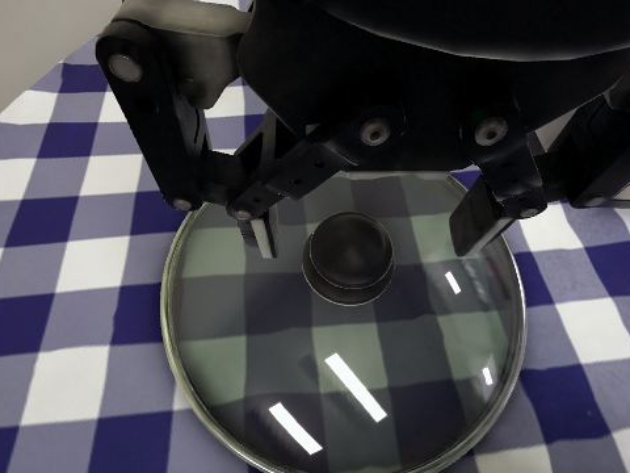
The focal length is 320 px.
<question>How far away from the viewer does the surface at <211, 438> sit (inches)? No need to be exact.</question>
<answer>7 inches</answer>
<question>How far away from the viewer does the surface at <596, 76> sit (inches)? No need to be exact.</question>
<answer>3 inches</answer>
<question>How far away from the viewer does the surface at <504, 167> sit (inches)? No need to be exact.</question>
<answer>3 inches</answer>
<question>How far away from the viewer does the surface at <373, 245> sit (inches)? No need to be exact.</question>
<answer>7 inches</answer>
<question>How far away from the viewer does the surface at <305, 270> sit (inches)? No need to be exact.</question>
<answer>8 inches</answer>
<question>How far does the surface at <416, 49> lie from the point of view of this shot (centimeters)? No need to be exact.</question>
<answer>6 centimeters</answer>
